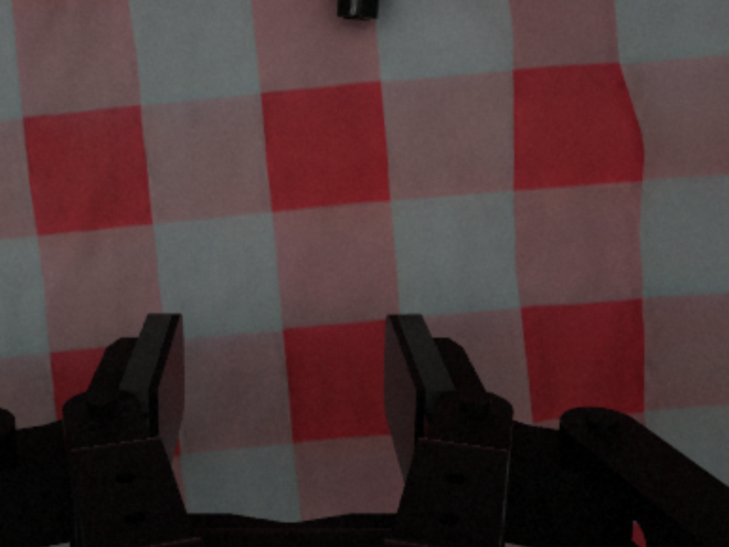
### Please tell me the depth of the surface at (298, 274) as seen from the camera. (Unit: centimetres)
~32.7 cm

### hey which is further back, the surface at (696, 525) or the surface at (647, 136)
The surface at (647, 136)

### Can you tell how far the surface at (83, 78) is from the camera? (Unit: centimetres)
~30.7 cm

### Depth ordering question: the surface at (226, 544) in front of the surface at (285, 125) relative to the camera? True or false?
True

### Work out how far the surface at (262, 168) is from the camera's viewpoint. (Unit: centimetres)
~31.8 cm

